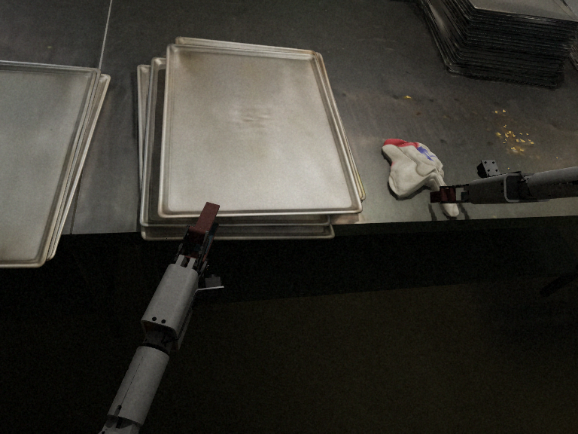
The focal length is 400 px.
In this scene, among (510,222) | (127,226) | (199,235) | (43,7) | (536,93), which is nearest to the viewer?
(199,235)

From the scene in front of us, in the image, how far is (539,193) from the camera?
0.570 m

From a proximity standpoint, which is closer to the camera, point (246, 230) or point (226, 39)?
point (246, 230)

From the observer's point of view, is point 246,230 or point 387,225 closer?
point 246,230

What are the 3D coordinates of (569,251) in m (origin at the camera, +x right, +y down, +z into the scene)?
(1.169, 0.143, 1.671)

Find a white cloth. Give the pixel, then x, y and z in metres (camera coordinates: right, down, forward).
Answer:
(409, 157), at (0.252, -0.125, 0.840)

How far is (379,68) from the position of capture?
107.2 cm

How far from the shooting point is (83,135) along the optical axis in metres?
0.727

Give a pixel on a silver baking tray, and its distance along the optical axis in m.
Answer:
(264,129), 0.756 m

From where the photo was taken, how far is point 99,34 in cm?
94.3

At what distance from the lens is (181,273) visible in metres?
0.509

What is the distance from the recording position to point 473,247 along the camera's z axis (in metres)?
1.591

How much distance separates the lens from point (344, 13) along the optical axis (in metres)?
1.221

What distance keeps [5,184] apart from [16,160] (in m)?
0.054

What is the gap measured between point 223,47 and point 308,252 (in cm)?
77.8

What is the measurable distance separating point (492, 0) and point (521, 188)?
76.0cm

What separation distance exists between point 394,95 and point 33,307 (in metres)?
1.163

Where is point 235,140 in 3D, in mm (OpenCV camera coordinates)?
(-97, -138, 724)

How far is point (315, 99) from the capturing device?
841 millimetres
